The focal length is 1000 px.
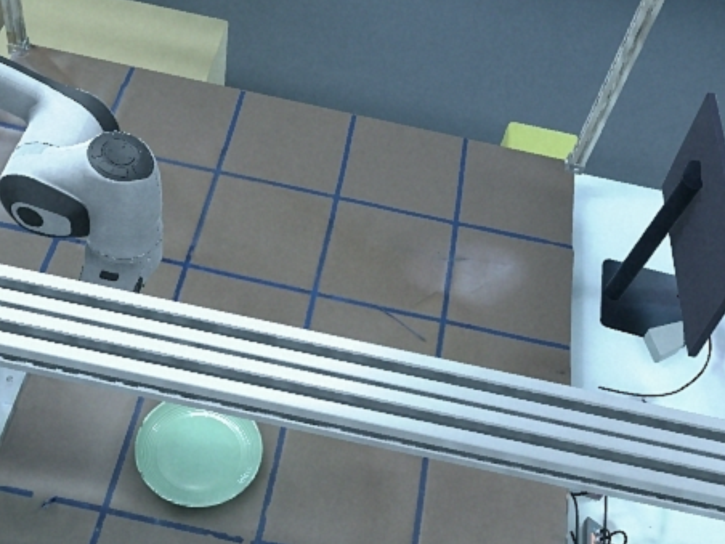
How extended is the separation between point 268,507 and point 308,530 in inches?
2.83

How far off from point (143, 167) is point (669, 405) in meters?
1.212

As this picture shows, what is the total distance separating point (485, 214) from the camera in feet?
6.583

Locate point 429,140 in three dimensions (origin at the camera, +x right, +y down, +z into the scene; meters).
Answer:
(0.139, -0.276, 2.108)

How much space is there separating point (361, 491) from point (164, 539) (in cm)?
31.8

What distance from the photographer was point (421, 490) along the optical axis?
1624 millimetres

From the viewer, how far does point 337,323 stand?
1.795 metres

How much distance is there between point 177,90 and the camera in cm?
208.4

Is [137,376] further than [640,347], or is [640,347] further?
[640,347]

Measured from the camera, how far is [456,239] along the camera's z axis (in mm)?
1955

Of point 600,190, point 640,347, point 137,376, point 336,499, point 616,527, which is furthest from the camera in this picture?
point 600,190

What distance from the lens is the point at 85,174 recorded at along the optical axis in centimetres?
106.0

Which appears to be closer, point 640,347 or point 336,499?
point 336,499

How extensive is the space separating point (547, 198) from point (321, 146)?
47.4 cm

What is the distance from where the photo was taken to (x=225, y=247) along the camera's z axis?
1857mm

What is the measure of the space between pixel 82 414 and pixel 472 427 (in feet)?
3.550

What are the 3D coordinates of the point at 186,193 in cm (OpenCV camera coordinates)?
(-33.8, -15.1, 192.2)

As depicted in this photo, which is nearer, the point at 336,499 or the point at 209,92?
the point at 336,499

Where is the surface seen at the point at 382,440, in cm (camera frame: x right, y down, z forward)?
(1.3, 11.2, 67.0)

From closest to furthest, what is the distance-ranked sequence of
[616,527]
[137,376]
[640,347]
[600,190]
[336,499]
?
1. [137,376]
2. [336,499]
3. [616,527]
4. [640,347]
5. [600,190]

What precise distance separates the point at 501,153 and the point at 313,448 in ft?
2.657

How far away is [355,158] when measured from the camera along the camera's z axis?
2045 mm

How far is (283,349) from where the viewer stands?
0.678 m
